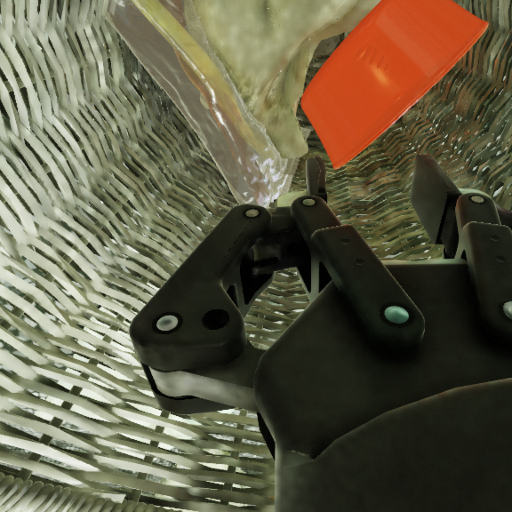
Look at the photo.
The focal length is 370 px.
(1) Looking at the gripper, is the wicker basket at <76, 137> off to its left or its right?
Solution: Left.
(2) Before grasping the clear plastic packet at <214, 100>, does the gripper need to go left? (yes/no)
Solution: Yes.
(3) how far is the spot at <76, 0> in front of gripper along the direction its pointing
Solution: 0.038 m.
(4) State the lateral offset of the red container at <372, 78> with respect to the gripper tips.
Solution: 0.009 m right.
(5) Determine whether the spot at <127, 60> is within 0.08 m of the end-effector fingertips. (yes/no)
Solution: No.
